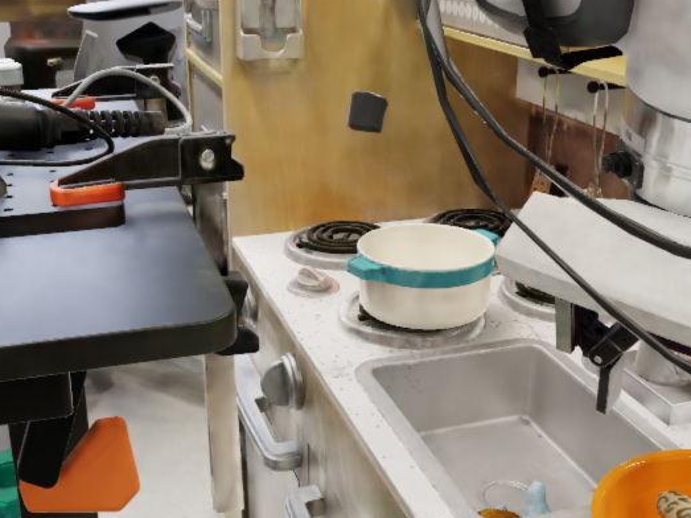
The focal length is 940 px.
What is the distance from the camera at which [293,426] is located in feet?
3.03

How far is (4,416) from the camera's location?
1.438ft

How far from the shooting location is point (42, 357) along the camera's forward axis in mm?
386

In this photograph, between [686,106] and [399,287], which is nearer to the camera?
[686,106]

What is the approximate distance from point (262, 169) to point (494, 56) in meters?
0.31

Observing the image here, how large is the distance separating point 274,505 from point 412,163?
17.21 inches

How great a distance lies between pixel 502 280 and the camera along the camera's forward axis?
95.0 centimetres

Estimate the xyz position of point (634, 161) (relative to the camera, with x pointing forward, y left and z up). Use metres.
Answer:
(0.418, -0.129, 0.043)

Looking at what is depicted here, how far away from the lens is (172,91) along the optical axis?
0.77m

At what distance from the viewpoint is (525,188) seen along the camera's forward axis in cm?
120.8

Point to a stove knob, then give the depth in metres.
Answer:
[312, 275], 0.946 metres

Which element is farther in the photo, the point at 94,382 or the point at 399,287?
the point at 94,382

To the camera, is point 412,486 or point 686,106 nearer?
point 686,106

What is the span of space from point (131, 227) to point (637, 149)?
27.2cm

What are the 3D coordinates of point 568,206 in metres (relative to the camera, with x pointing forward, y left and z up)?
(0.414, -0.099, 0.023)

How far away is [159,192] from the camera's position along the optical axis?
0.59m

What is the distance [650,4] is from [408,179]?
0.78 metres

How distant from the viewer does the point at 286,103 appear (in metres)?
1.07
